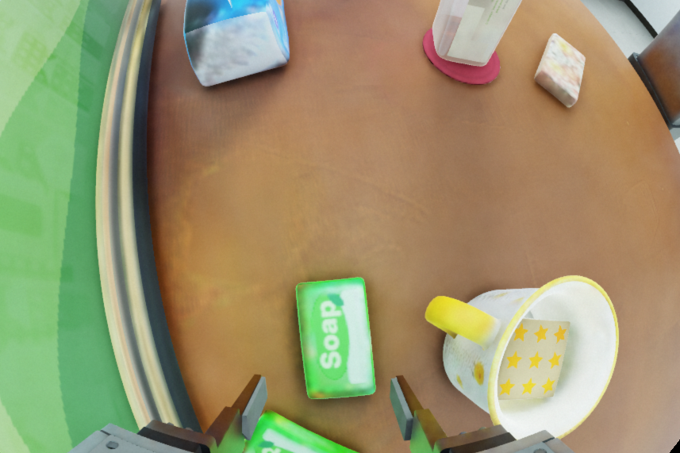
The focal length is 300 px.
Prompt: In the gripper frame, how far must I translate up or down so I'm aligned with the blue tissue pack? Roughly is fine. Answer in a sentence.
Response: Go 25 centimetres up.

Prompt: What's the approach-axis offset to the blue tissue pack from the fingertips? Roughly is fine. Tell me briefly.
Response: About 3 centimetres.

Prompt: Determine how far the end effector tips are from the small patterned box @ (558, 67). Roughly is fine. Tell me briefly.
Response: 38 centimetres.

